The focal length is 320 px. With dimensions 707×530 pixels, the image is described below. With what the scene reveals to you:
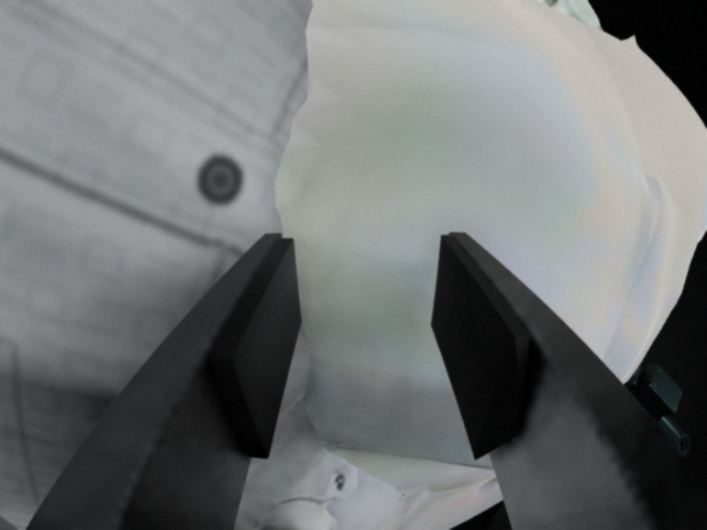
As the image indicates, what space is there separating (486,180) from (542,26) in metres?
0.092

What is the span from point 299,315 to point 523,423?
0.056 m

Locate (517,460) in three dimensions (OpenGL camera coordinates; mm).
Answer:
(22, -26, -33)

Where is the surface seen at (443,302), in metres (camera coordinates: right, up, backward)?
(0.020, -0.008, -0.067)

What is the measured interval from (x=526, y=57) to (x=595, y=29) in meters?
0.155

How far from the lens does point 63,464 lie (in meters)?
0.068

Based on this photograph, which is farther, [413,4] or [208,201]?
[208,201]

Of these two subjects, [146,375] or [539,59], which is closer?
[146,375]

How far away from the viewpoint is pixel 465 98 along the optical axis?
70 millimetres

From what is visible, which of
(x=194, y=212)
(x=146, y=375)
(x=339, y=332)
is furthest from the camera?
(x=339, y=332)

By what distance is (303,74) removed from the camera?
0.331 feet

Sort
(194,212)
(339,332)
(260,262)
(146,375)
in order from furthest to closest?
1. (339,332)
2. (194,212)
3. (260,262)
4. (146,375)

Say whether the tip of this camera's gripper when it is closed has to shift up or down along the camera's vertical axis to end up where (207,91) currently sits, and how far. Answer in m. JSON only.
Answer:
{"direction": "up", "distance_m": 0.055}

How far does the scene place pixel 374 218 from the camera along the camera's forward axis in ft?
0.313

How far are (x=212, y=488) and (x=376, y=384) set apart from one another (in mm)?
97

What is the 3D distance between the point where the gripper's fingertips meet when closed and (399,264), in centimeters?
2.8

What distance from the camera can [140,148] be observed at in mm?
69

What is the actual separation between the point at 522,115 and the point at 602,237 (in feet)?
0.180

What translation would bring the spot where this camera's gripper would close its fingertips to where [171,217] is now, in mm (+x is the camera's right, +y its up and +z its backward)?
(-56, 18, -6)

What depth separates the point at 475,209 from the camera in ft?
0.293

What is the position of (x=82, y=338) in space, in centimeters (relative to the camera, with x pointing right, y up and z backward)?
(-8.2, -2.2, -6.9)

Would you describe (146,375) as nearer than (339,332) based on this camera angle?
Yes

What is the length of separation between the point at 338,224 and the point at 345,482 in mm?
181

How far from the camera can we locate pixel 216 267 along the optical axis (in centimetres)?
9.4

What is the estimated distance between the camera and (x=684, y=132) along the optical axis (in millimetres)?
108

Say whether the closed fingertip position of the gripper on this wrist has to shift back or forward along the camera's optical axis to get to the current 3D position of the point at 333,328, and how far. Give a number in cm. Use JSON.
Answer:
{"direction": "forward", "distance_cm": 4.2}

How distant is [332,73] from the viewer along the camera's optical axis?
0.067 meters
